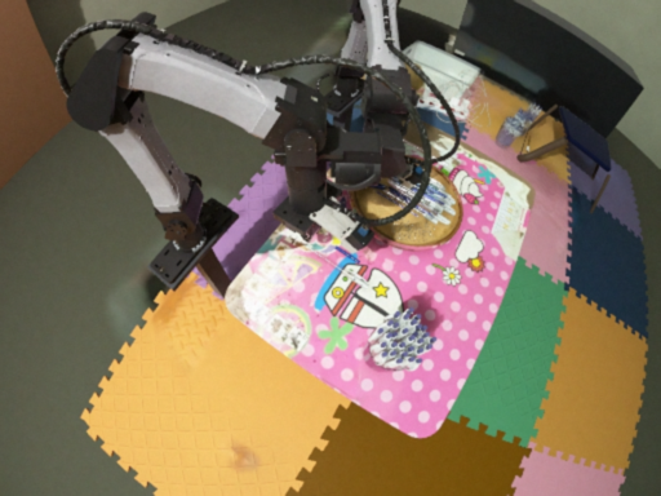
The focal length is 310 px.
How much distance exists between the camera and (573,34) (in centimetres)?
105.4

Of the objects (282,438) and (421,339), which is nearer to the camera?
(421,339)

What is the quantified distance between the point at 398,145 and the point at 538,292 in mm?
839

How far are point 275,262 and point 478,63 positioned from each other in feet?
6.13

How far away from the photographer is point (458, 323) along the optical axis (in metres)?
0.57

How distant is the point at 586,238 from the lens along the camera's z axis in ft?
3.48

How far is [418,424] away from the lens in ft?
1.55

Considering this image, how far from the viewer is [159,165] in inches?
15.08

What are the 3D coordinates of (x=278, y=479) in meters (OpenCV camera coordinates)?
(-0.132, 0.586, 0.632)

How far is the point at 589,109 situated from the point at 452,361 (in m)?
1.85

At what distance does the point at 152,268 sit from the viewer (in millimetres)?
558

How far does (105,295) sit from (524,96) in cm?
236.2

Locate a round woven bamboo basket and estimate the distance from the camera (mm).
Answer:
(415,246), 620 mm

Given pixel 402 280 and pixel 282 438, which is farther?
pixel 282 438

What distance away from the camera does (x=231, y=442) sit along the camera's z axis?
66.9cm

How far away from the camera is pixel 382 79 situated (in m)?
0.27

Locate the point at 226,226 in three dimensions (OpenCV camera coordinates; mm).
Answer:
(-216, -44, 625)

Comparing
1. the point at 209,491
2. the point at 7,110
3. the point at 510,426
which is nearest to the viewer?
the point at 209,491
